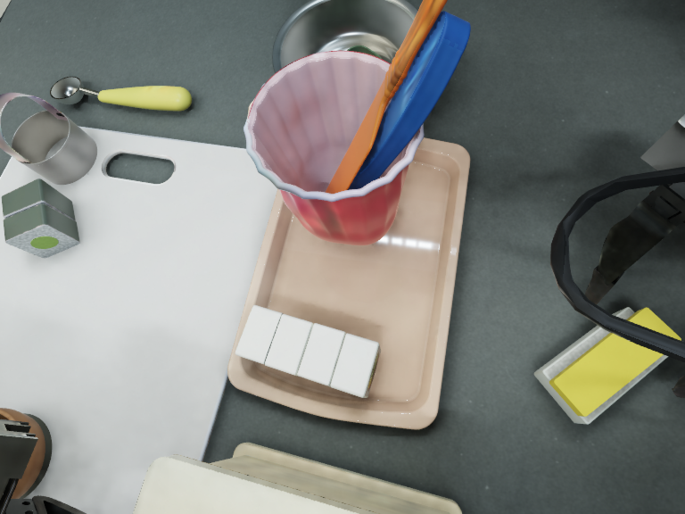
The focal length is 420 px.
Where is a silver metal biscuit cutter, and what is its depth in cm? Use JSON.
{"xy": [29, 150], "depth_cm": 37.6}
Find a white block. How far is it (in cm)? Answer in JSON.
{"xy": [317, 352], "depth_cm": 26.2}
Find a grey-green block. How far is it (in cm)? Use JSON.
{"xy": [40, 236], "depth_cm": 33.0}
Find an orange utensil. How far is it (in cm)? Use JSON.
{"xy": [422, 31], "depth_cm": 19.3}
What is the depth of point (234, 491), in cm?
17.9
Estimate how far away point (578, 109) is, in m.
0.344
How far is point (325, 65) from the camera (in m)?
0.253
